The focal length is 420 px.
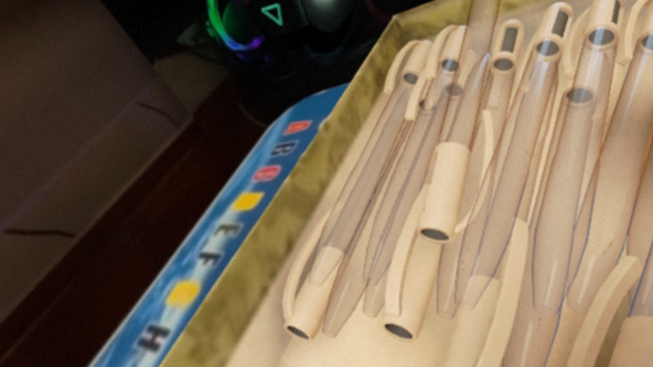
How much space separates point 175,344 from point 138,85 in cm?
59.0

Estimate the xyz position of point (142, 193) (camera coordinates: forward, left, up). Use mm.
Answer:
(590, 266, -12)

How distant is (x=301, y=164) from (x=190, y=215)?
0.553 meters

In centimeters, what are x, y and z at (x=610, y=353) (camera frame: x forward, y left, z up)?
(8.9, -5.6, -3.3)

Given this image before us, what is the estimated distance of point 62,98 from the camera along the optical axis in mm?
521

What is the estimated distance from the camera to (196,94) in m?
0.614

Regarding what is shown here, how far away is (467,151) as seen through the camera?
0.401 feet

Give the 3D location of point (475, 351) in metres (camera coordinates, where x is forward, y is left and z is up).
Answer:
(0.092, -0.030, -0.034)

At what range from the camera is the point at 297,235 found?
13.6cm

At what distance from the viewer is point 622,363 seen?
70mm

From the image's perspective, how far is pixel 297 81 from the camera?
2.209 feet

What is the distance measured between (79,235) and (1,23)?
0.275 metres

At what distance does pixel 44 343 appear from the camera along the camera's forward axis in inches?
19.19

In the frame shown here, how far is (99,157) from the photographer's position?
556 millimetres

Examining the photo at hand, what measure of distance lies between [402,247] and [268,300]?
42 millimetres

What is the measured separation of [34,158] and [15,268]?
131 millimetres

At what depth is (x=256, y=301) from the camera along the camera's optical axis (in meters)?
0.121
